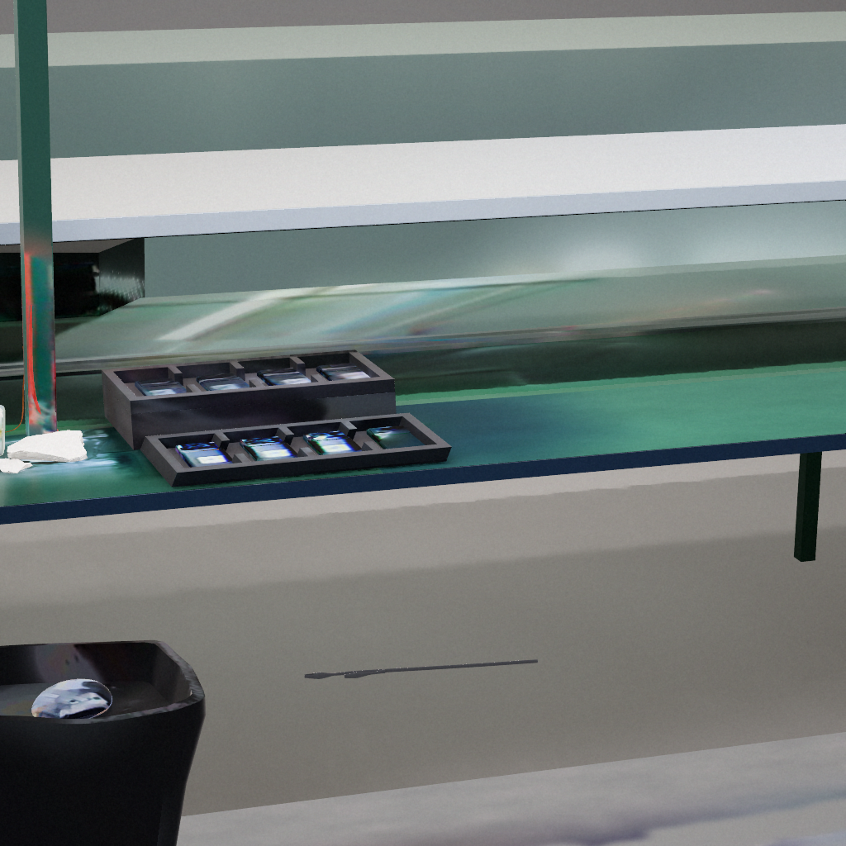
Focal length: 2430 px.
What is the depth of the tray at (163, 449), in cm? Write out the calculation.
True span ~ 50.4 cm
Edges: (150, 462), (439, 436)
Apparent span = sqrt((439 - 150)**2 + (462 - 436)**2) = 290 px
Depth = focal length * true span / apparent span = 2430 * 50.4 / 290 = 422.3 cm
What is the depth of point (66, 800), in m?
3.757
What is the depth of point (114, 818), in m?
3.788
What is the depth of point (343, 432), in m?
4.292
